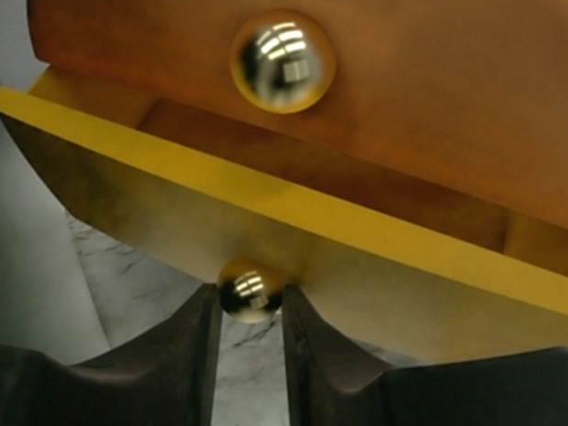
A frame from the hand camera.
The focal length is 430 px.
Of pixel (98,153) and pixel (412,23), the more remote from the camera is pixel (98,153).
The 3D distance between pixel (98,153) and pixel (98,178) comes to 2.0 centimetres.
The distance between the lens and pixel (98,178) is 13.5 centimetres.
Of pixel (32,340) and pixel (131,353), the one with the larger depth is pixel (32,340).
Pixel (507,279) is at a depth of 10.1 centimetres.
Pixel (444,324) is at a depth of 12.8 centimetres.
